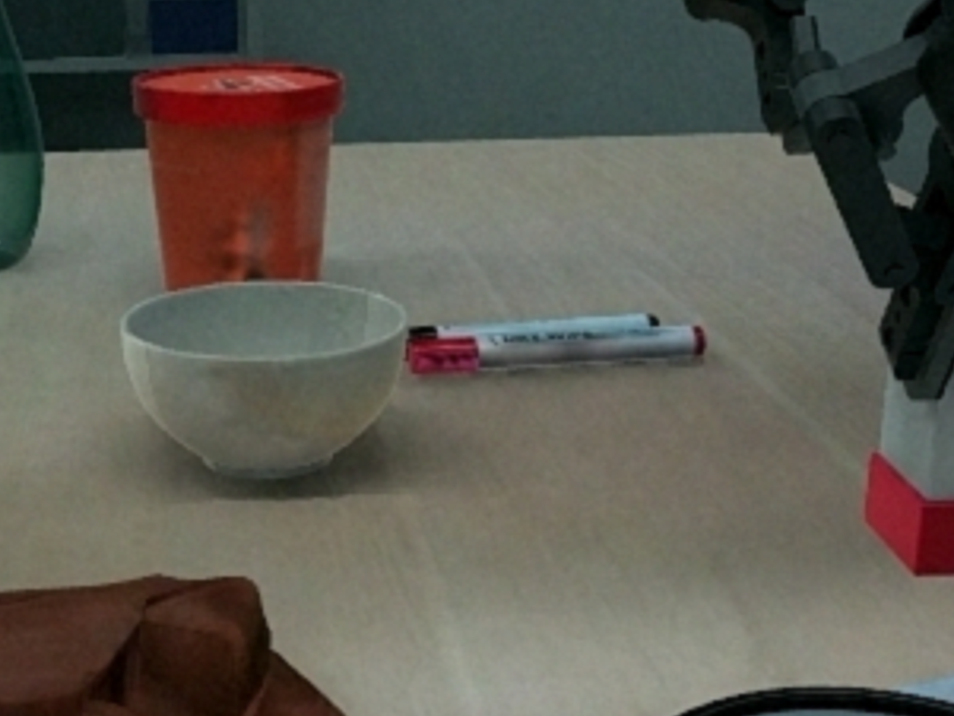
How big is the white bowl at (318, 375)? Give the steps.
Actual span: about 10.3 cm
Edge pixels: (133, 380), (395, 380)
Span in pixels = 395 - 133 = 262 px
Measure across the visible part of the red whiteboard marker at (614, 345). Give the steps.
Actual span: about 11.4 cm
Edge pixels: (479, 353), (706, 341)
Span in pixels = sqrt((706 - 479)^2 + (353 - 341)^2) = 227 px
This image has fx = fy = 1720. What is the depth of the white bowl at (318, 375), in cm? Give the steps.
Depth = focal length * actual span / span in pixels = 1720 * 10.3 / 262 = 67.6 cm
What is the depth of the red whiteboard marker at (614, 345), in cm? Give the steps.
Depth = focal length * actual span / span in pixels = 1720 * 11.4 / 227 = 86.4 cm
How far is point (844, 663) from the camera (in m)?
0.539
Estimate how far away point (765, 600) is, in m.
0.584
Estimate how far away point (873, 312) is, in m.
0.930
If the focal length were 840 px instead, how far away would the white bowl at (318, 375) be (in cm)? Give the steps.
Depth = focal length * actual span / span in pixels = 840 * 10.3 / 262 = 33.0 cm
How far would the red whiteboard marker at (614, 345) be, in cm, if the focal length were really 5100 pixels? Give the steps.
Depth = focal length * actual span / span in pixels = 5100 * 11.4 / 227 = 256.1 cm
